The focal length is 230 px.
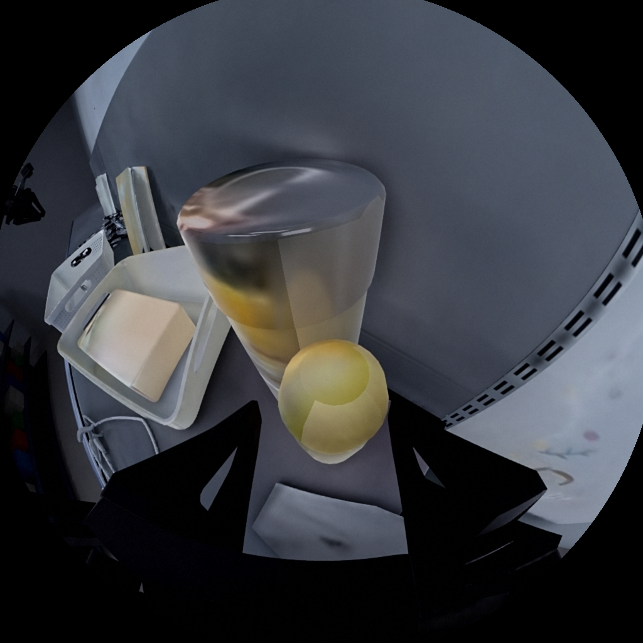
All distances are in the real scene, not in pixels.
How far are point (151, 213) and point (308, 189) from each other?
391 mm

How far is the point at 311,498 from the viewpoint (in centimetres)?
15.2

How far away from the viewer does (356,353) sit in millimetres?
78

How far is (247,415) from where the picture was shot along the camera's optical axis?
0.087m

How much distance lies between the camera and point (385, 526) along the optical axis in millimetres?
133

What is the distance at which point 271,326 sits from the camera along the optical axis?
0.285 ft

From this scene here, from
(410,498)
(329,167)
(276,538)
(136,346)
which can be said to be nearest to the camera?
(410,498)

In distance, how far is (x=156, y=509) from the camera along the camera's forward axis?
0.094 ft

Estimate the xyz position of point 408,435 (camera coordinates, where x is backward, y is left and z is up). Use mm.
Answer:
(-77, -33, -44)

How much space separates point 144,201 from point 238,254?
434mm

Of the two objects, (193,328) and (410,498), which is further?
(193,328)

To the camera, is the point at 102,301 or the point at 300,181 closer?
the point at 300,181

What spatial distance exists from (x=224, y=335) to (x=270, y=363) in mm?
151

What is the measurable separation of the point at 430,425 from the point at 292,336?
0.211ft

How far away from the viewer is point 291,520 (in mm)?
140

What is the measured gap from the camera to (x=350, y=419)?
0.070 m

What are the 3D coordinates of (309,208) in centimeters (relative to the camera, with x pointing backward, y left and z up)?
(-6.5, 0.4, 3.4)
